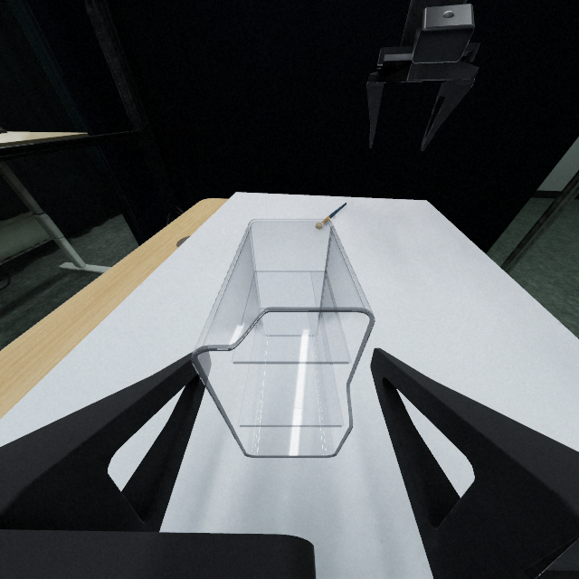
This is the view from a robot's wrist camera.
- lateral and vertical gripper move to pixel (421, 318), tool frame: 14.5 cm to the right, 4.8 cm down
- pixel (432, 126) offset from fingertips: 19.2 cm to the right, 15.9 cm up, 26.7 cm forward
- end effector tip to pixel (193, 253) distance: 28.5 cm
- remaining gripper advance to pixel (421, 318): 10.9 cm
